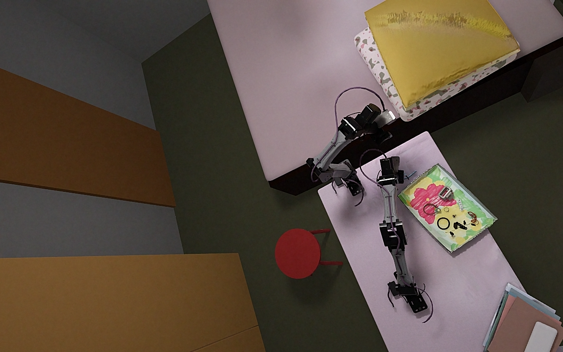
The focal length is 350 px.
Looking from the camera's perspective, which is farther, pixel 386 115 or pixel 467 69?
pixel 467 69

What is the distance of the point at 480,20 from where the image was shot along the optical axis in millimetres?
1754

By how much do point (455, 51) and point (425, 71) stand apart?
6.40 inches

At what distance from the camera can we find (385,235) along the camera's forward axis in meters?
1.432

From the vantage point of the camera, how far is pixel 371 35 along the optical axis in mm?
2132

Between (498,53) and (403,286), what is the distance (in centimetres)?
123.8

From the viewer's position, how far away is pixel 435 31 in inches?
71.66

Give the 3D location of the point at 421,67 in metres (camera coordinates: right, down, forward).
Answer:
(0.742, -0.572, 1.851)

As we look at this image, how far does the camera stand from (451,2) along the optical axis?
6.040ft

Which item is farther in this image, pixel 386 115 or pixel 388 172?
pixel 388 172

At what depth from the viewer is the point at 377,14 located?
6.578ft

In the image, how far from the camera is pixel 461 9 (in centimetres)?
180.3

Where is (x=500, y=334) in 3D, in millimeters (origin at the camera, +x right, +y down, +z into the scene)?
(888, 642, 1415)

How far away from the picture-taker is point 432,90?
6.005 feet

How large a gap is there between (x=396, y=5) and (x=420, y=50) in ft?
1.086

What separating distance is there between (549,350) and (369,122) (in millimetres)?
1105

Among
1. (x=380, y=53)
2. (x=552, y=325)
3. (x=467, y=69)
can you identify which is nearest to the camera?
(x=552, y=325)

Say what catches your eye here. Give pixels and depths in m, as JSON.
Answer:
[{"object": "yellow pillow", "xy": [426, 32], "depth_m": 1.840}, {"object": "open box tray", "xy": [414, 203], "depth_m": 1.739}, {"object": "small stool", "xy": [295, 262], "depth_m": 2.267}, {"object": "white case", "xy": [544, 340], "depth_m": 1.336}]
